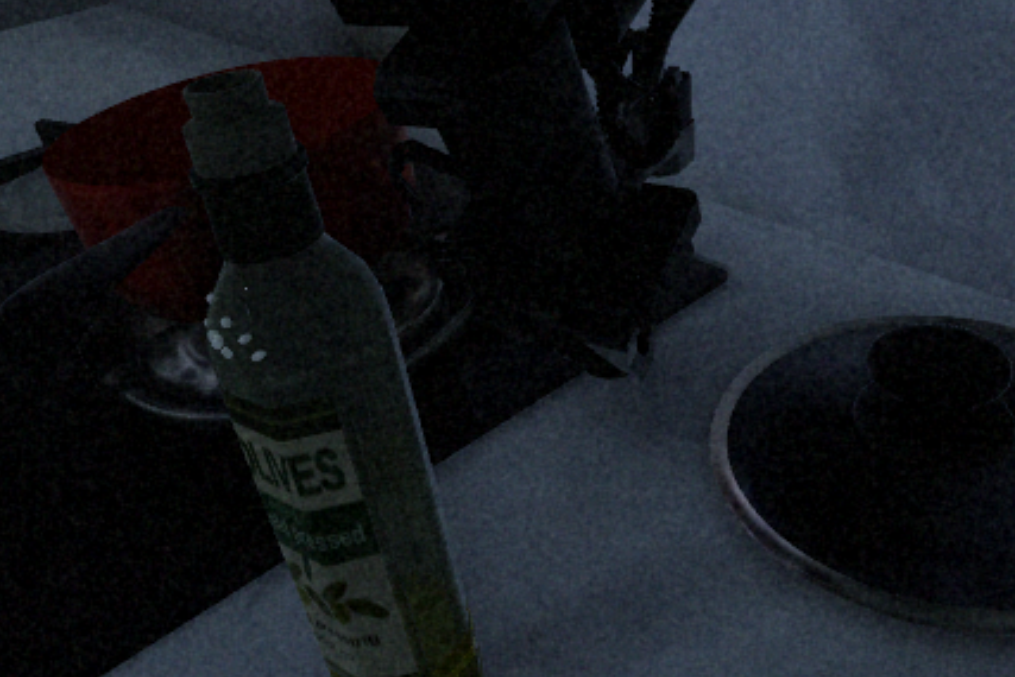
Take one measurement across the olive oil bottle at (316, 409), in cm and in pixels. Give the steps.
True size ≈ 4.8 cm
Opposite edges: (235, 433), (408, 384)
Size in the image = sqrt((408 - 235)^2 + (433 - 384)^2) = 180 px
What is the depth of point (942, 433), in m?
0.36
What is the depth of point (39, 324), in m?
0.29
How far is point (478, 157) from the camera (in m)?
0.32
